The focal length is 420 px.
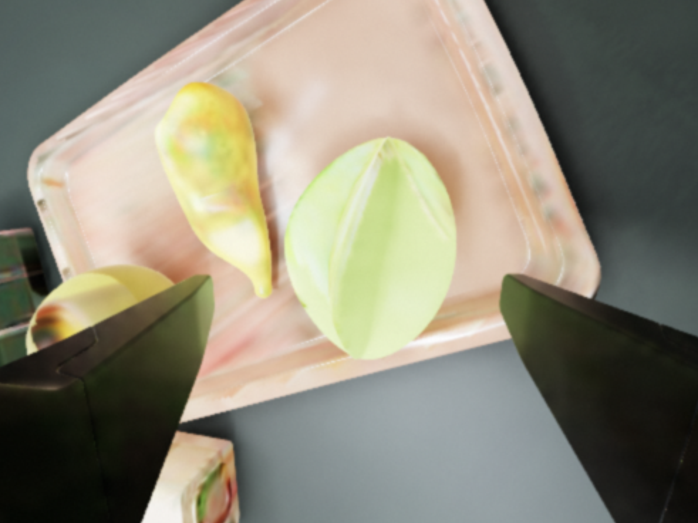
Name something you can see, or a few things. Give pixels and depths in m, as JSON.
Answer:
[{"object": "green star fruit", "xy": [371, 242], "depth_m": 0.123}, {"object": "yellow produce", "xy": [192, 154], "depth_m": 0.139}]

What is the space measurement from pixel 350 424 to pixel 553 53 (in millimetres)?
155

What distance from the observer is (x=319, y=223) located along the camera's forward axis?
13.5 cm

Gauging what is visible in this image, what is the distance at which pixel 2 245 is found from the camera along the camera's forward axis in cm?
20.1

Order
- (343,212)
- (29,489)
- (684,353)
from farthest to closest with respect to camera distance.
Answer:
(343,212)
(684,353)
(29,489)

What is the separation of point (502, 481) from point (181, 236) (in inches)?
6.29

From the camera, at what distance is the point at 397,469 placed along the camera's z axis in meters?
0.182

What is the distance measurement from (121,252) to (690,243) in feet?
0.734

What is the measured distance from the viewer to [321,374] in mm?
170

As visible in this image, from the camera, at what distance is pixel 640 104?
13.0cm

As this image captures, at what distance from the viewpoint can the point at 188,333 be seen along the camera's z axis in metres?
0.089

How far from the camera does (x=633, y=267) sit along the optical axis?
14.1 cm

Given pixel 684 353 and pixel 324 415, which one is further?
pixel 324 415

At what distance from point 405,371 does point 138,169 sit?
5.84 inches

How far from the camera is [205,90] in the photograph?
5.31 inches

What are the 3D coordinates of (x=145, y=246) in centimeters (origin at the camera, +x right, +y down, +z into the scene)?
(-9.8, -0.8, 19.7)

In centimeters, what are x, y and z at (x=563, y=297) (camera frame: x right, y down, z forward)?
(4.4, 0.7, 9.3)

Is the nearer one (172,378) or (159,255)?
(172,378)
